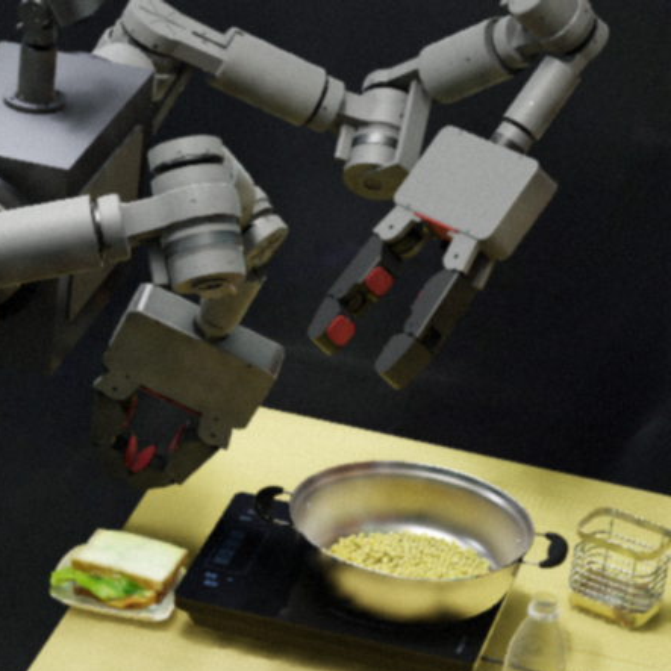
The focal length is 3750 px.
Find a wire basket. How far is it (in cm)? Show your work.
Position in the image: (606, 585)
Edges: (610, 620), (628, 513)
Size in the image = √((628 − 610)² + (620 − 513)²) = 109 px
Real size ≈ 12.6 cm
Depth = focal length × real size ÷ size in the image = 3750 × 12.6 ÷ 109 = 433.5 cm
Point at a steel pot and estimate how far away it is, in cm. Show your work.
Position in the image: (386, 489)
Edges: (297, 542), (567, 542)
Size in the image = 567 − 297 = 270 px
Real size ≈ 30.0 cm
Depth = focal length × real size ÷ size in the image = 3750 × 30.0 ÷ 270 = 416.7 cm
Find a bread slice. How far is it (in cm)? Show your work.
Position in the image: (93, 558)
Edges: (83, 546), (178, 571)
Size in the image = √((178 − 83)² + (571 − 546)²) = 98 px
Real size ≈ 11.1 cm
Depth = focal length × real size ÷ size in the image = 3750 × 11.1 ÷ 98 = 424.7 cm
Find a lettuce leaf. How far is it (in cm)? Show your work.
Position in the image: (109, 585)
Edges: (51, 576), (153, 593)
Size in the image = √((153 − 51)² + (593 − 576)²) = 103 px
Real size ≈ 11.5 cm
Depth = focal length × real size ÷ size in the image = 3750 × 11.5 ÷ 103 = 418.7 cm
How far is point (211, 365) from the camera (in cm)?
408.7
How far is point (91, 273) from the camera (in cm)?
405.1
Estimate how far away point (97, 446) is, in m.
4.26
